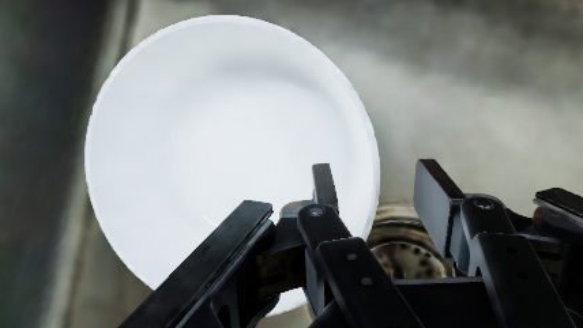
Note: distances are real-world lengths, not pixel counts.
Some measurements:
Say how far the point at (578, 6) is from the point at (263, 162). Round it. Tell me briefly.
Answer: ~0.18 m
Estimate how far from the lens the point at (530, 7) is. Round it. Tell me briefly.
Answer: 0.22 m, roughly.
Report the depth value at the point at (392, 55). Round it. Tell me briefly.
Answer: Estimated at 0.24 m.
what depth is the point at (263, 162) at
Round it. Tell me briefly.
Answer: Roughly 0.26 m.
